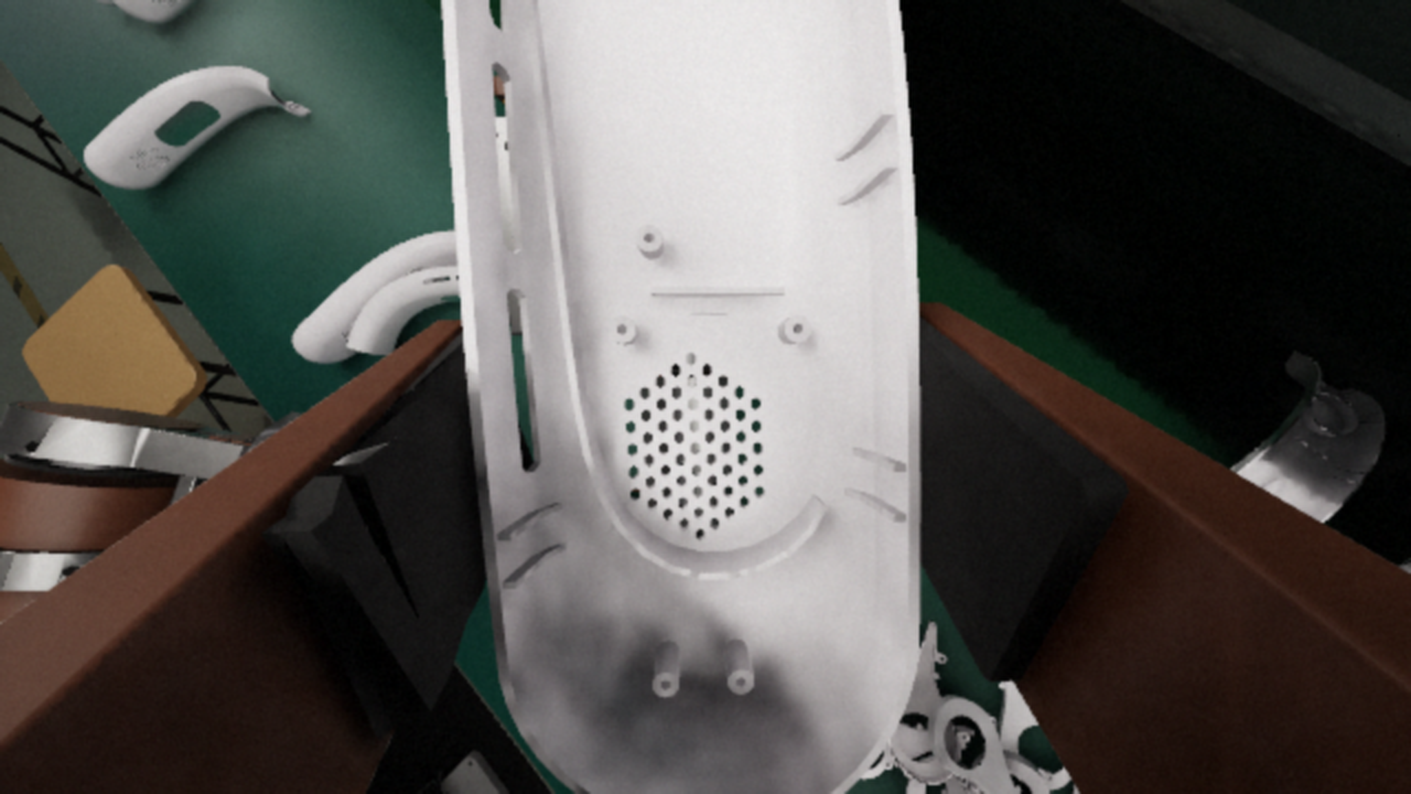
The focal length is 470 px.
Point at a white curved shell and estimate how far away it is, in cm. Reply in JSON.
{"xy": [790, 230], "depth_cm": 7.0}
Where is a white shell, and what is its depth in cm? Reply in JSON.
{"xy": [1315, 451], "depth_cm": 30.9}
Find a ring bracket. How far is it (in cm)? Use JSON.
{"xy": [988, 779], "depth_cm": 29.4}
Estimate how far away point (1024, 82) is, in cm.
41.4
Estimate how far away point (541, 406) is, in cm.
6.5
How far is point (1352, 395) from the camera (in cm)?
32.7
